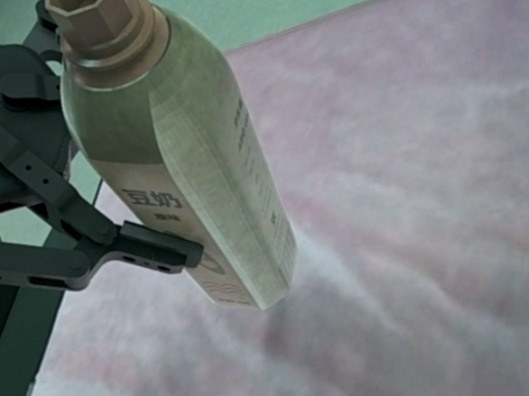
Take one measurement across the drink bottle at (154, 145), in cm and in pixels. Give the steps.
Physical size ~ 6.2 cm
Endpoints: (105, 182), (238, 82)
Size in the image = sqrt((238 - 105)**2 + (182 - 82)**2) = 166 px
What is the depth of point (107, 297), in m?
0.513
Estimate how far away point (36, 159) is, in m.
0.244
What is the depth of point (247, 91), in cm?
51.9
